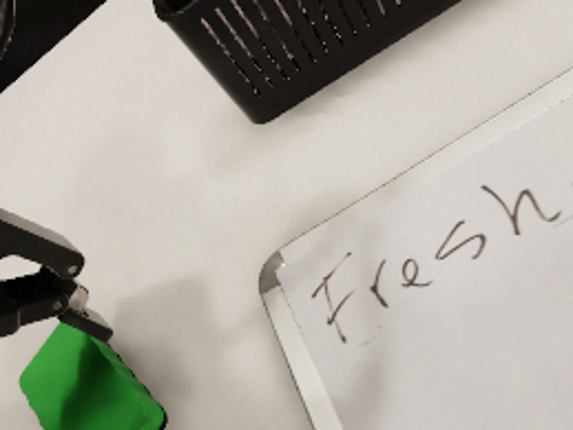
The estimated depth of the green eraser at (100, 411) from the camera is 0.265 meters.
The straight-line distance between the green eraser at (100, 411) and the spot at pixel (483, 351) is 0.190 meters.
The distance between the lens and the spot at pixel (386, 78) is 0.320 meters.
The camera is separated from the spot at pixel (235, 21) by 0.274 meters.
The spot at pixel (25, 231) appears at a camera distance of 0.199 meters.
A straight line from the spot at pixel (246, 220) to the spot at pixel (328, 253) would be 0.070 meters long.
